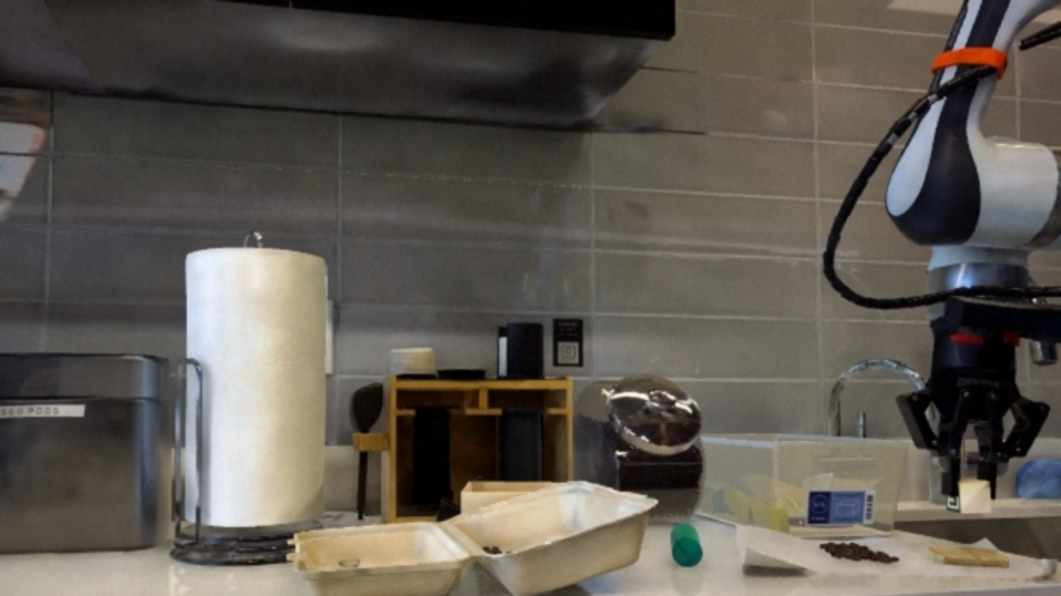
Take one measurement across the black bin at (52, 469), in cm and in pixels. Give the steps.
Real span ≈ 16.5 cm
Opposite edges: (48, 400), (48, 554)
Span in pixels = 554 − 400 = 154 px
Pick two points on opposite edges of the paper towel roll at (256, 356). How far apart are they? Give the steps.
Real span ≈ 28.0 cm
Opposite edges: (256, 248), (256, 525)
Span in pixels = 525 − 248 = 277 px
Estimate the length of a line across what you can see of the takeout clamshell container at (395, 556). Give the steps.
Real span ≈ 27.4 cm
Opposite edges: (309, 583), (647, 520)
Span in pixels = √((647 − 309)² + (583 − 520)²) = 344 px
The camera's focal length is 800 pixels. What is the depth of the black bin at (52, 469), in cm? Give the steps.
Distance from the camera = focal length × real span ÷ span in pixels = 800 × 16.5 ÷ 154 = 85.7 cm
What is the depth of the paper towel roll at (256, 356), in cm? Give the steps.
Distance from the camera = focal length × real span ÷ span in pixels = 800 × 28.0 ÷ 277 = 80.9 cm
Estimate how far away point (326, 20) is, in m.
0.934
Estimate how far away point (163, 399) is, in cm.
94.1
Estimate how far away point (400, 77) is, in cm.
109.3
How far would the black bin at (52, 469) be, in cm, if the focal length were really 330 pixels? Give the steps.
Distance from the camera = focal length × real span ÷ span in pixels = 330 × 16.5 ÷ 154 = 35.4 cm
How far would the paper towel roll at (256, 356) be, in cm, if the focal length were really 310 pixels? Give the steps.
Distance from the camera = focal length × real span ÷ span in pixels = 310 × 28.0 ÷ 277 = 31.3 cm
